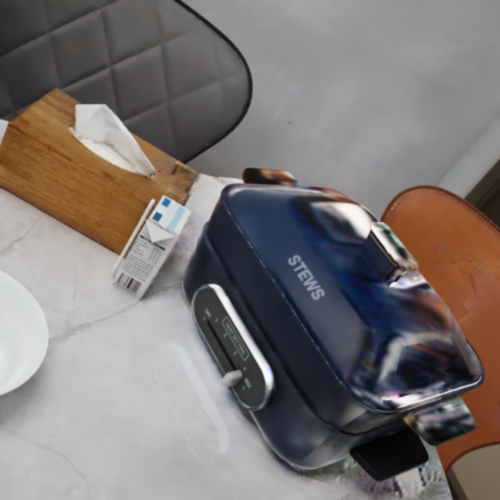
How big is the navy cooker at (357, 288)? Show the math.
Physical span ≈ 27.9 cm
Edges: (291, 188), (429, 398)
Span in the image = √((429 − 291)² + (398 − 188)²) = 251 px
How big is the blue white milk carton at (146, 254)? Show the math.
Physical span ≈ 12.4 cm
Edges: (125, 292), (177, 203)
Span in the image = √((177 − 125)² + (292 − 203)²) = 103 px
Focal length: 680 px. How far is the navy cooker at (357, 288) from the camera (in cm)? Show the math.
Depth = focal length × physical span / span in the image = 680 × 27.9 / 251 = 75.6 cm
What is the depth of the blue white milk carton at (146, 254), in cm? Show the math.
Depth = focal length × physical span / span in the image = 680 × 12.4 / 103 = 81.9 cm
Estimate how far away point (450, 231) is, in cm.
117.1
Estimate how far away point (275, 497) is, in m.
0.70
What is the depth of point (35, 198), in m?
0.82
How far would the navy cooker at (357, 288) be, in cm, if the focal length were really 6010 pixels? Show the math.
Depth = focal length × physical span / span in the image = 6010 × 27.9 / 251 = 668.0 cm
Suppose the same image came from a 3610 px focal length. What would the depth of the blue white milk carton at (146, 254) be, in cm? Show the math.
Depth = focal length × physical span / span in the image = 3610 × 12.4 / 103 = 434.6 cm
